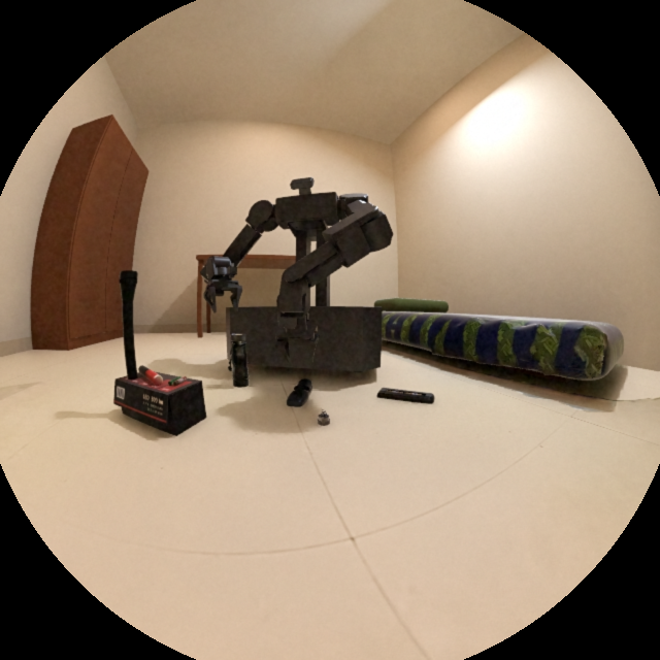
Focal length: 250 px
(1) Please compare the slim black remote at <401, 393> and the long black flashlight at <127, 278> and say which is nearer to the camera. Format: JSON
Solution: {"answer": "long black flashlight"}
(2) Depth estimate for the point at <427, 324>, please. (in m) Format: JSON
Solution: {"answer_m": 1.139}
(3) What is the distance between the camera and the point at <565, 218>, in m? Format: JSON
Solution: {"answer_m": 0.986}
